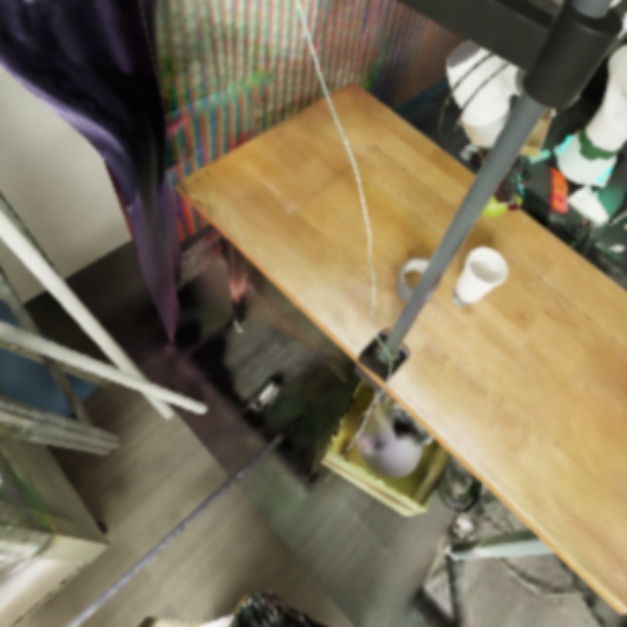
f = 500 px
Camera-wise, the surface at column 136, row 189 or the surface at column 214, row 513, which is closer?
surface at column 136, row 189
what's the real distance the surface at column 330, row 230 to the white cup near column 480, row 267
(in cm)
35.2
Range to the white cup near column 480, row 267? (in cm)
107.6
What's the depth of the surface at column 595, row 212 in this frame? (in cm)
127.1
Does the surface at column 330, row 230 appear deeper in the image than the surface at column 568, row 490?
yes
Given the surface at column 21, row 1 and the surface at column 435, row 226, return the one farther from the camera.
surface at column 435, row 226
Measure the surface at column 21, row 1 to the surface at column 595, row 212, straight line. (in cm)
137.6
